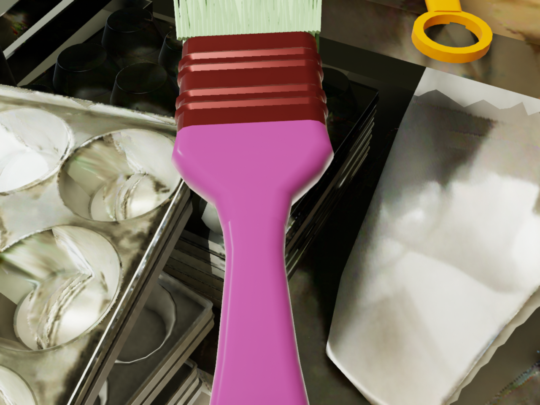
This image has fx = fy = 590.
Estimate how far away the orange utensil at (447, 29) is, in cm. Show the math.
True span: about 2.6 cm
Endpoints: (415, 19), (490, 43)
Span in pixels = sqrt((490 - 415)^2 + (43 - 19)^2) = 79 px
Depth = focal length * true span / span in pixels = 590 * 2.6 / 79 = 19.4 cm
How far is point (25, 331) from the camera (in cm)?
31.6
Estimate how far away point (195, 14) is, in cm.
16.6
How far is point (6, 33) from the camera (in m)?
0.62
